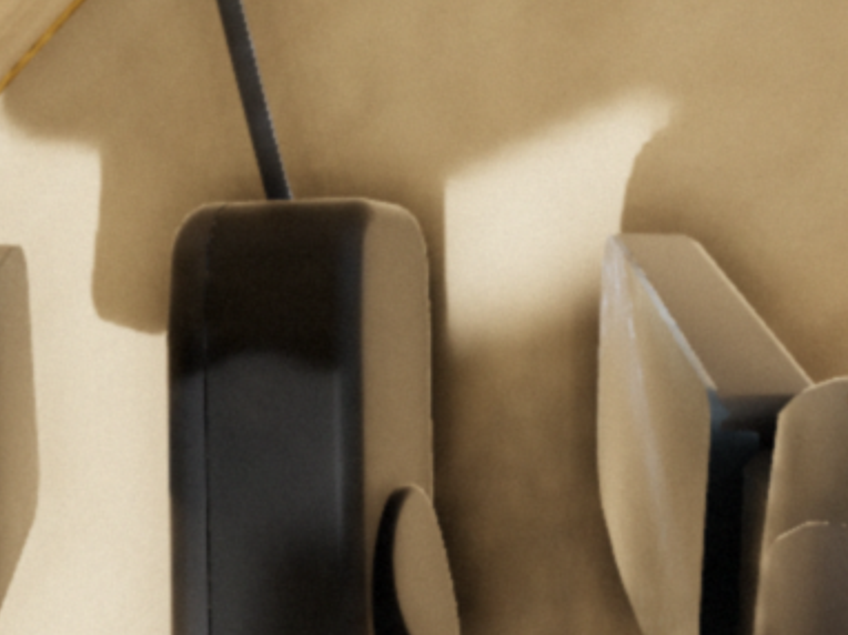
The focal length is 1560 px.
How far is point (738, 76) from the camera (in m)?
0.12
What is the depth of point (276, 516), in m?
0.11
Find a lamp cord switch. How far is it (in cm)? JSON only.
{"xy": [278, 549], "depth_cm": 11.1}
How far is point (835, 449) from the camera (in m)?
0.07
